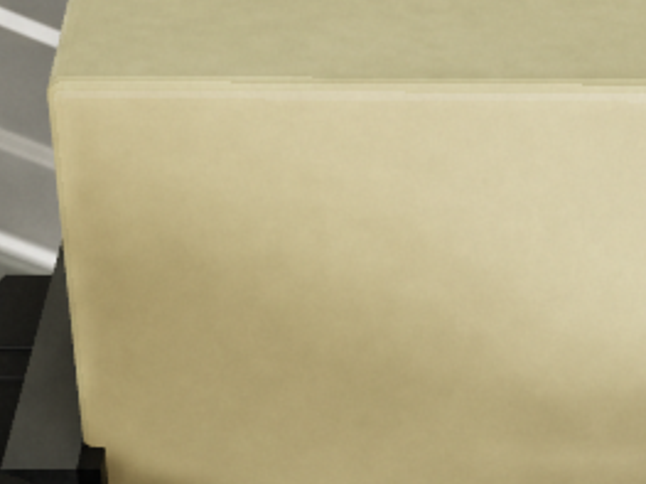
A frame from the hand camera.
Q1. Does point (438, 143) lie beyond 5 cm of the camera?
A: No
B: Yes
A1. B

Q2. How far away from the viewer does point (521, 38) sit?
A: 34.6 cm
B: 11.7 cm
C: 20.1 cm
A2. B

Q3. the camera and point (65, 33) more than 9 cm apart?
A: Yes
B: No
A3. A

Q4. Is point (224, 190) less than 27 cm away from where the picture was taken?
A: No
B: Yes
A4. B

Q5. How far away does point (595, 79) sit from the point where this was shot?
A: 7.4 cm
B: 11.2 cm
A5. B

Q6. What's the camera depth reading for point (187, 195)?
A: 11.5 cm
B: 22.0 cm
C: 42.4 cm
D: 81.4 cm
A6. A

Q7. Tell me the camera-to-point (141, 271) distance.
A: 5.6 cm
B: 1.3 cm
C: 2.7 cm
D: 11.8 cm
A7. D

